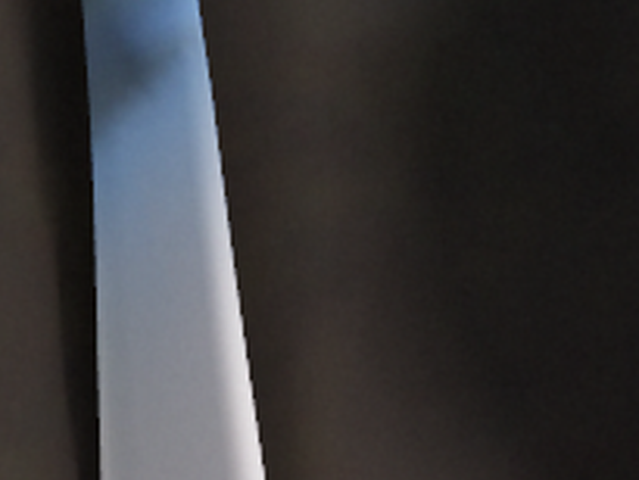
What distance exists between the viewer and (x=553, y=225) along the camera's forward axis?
21.0 cm

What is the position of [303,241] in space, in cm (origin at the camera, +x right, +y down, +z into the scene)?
(-0.1, 0.0, 20.9)

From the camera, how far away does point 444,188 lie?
0.212 meters

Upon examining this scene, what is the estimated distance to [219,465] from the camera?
192 mm

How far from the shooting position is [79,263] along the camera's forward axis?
0.208 metres

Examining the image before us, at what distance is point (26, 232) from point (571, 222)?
0.050m

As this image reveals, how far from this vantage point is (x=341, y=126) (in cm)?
21.6

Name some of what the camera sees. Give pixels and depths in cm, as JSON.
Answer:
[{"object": "silver spoon", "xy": [138, 29], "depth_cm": 20.9}]

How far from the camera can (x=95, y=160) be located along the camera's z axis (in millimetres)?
204

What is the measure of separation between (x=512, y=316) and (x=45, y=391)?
0.139 ft

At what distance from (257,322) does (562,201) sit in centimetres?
3.1

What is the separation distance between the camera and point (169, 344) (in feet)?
0.646

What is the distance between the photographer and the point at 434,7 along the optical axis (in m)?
0.223

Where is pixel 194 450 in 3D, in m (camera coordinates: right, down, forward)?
(-0.011, 0.018, 0.193)
